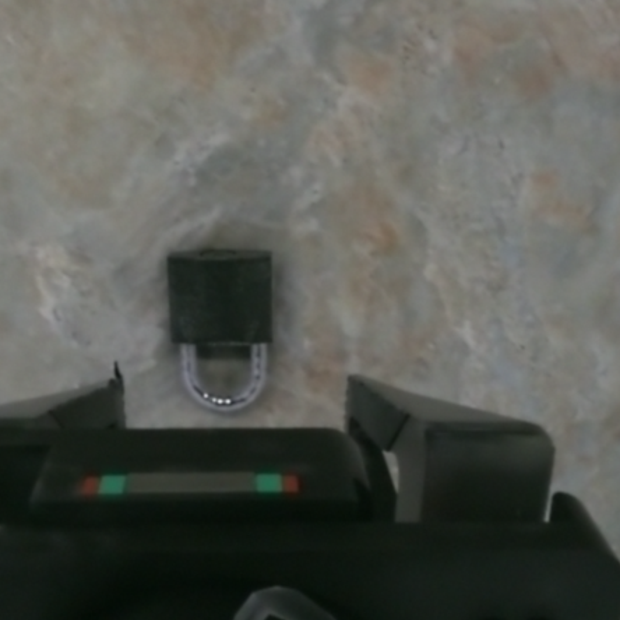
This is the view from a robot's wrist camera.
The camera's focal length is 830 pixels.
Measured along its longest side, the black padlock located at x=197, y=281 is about 2.0 inches.
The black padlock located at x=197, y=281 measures 1.3 inches across.
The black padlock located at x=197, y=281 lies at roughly 9.8 inches from the camera.
